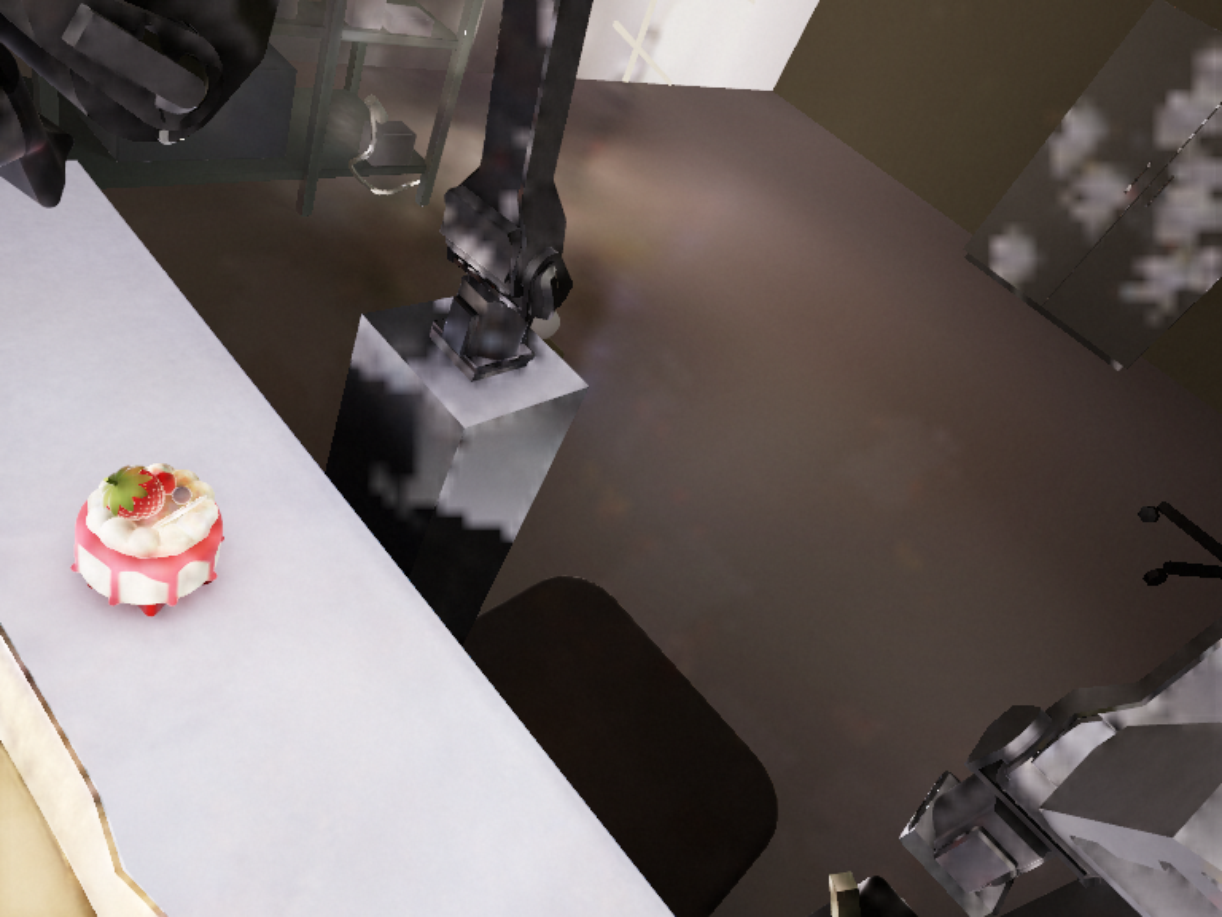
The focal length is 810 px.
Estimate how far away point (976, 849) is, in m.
0.463
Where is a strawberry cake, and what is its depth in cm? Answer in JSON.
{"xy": [166, 527], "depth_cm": 38.9}
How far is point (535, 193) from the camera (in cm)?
54.6
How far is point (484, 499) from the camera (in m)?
0.724
